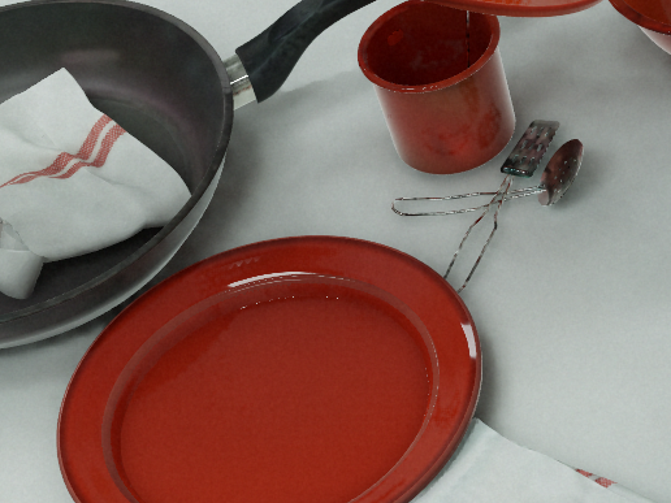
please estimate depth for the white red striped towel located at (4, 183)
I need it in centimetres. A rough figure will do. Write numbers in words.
One hundred ninety-three centimetres
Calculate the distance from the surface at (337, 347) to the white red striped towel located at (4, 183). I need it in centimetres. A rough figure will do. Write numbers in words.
Twenty-eight centimetres
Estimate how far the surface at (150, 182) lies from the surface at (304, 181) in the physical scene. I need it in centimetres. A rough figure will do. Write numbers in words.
Ten centimetres
